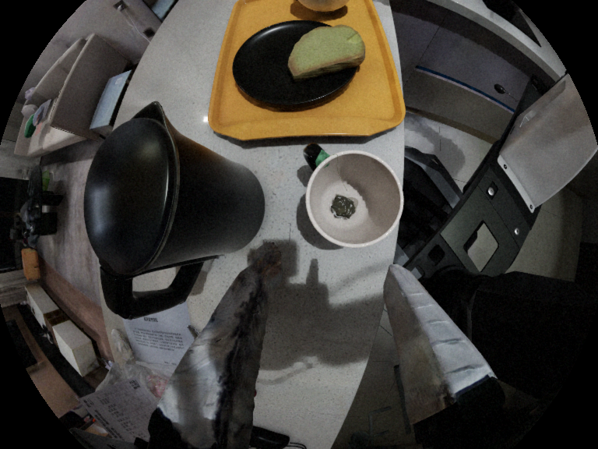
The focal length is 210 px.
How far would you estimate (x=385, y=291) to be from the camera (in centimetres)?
7.9

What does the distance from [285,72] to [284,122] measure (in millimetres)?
106

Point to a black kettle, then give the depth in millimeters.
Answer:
[195,192], 132 millimeters

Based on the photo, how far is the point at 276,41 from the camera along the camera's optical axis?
10.75 inches

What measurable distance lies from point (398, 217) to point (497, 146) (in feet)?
1.018

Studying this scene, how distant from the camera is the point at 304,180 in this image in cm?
28.5

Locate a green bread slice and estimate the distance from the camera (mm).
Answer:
(345, 53), 233 mm

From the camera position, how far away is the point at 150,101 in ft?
1.015

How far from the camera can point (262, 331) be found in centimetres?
6.6

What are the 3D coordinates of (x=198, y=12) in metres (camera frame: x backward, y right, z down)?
(-0.300, -0.252, -0.534)

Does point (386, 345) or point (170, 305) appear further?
point (386, 345)

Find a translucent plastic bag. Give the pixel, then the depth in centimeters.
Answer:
(131, 371), 27.5 centimeters

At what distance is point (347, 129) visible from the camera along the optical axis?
0.249 m

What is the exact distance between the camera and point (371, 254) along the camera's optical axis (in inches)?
10.95

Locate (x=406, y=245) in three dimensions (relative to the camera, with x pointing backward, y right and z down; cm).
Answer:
(-84.1, 46.4, 8.9)

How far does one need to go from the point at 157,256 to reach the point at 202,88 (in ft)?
1.075

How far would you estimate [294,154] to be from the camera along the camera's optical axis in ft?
0.936

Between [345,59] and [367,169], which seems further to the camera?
[345,59]

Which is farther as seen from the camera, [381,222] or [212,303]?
[212,303]

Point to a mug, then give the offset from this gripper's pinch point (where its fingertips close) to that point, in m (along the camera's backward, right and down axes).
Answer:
(361,203), offset (-0.182, 0.072, -0.049)

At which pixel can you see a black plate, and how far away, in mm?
(268, 68), 275 mm

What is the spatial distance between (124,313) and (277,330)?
0.718 ft
